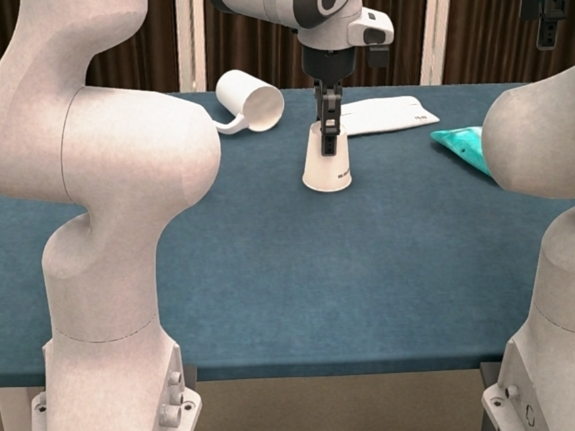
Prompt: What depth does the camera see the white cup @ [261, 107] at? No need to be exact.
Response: Roughly 1.7 metres

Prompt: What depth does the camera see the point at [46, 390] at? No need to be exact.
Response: Roughly 1.0 metres

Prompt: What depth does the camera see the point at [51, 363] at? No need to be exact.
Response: Roughly 1.0 metres

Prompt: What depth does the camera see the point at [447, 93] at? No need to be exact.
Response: Roughly 1.8 metres

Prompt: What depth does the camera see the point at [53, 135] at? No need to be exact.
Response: Roughly 0.9 metres

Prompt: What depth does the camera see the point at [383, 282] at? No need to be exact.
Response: Roughly 1.3 metres

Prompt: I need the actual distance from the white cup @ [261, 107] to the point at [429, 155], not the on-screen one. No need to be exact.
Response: Roughly 0.3 metres

